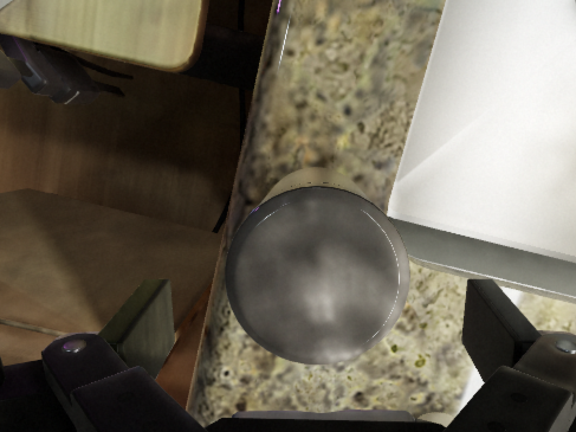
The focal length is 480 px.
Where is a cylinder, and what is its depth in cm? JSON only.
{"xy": [297, 304], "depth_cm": 17.2}
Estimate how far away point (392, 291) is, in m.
0.171
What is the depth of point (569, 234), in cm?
44.8
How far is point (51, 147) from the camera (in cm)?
112.1
